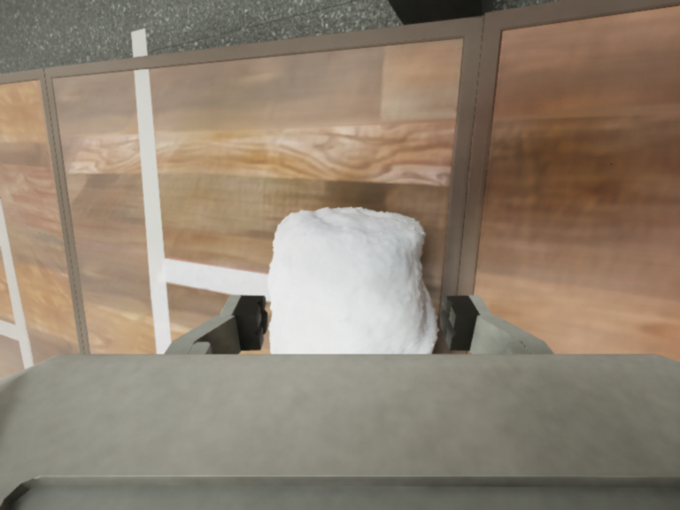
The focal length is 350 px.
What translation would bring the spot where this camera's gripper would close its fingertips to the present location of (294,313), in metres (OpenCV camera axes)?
(-0.031, 0.008, 0.030)

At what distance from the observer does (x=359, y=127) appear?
25.7 centimetres

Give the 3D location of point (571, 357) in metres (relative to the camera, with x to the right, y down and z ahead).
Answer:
(0.069, 0.030, 0.105)

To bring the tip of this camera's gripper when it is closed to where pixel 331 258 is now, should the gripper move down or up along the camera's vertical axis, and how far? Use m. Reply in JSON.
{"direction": "up", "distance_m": 0.021}

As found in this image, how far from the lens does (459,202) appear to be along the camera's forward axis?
0.781 ft

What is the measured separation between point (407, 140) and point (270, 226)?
0.443 ft

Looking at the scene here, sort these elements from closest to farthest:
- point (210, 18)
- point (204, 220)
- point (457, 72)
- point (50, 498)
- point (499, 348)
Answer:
point (50, 498) < point (499, 348) < point (457, 72) < point (204, 220) < point (210, 18)

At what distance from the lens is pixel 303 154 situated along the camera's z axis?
28.0 cm

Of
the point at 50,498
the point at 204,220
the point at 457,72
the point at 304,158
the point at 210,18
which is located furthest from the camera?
the point at 210,18

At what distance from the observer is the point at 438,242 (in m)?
0.249

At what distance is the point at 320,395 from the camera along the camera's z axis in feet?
0.299

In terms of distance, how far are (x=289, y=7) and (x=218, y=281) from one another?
0.968m

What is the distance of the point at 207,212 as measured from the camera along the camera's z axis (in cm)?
33.3

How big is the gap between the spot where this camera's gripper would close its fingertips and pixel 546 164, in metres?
0.153

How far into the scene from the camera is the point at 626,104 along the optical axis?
194mm

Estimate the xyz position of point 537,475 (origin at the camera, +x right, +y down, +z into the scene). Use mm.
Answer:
(41, 46, 73)

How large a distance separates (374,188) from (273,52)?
5.21 inches

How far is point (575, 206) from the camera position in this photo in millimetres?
212

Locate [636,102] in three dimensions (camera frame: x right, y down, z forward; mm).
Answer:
(161, -83, 192)

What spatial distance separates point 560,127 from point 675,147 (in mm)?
56

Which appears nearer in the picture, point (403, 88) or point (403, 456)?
point (403, 456)

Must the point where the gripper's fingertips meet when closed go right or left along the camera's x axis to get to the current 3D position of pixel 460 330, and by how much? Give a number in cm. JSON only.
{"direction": "right", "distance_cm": 4.2}

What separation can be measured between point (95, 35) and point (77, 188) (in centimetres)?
132.9

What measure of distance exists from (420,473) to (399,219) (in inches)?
6.18

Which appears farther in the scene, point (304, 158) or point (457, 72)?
point (304, 158)

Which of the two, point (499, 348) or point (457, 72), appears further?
point (457, 72)

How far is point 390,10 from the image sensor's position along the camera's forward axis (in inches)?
34.81
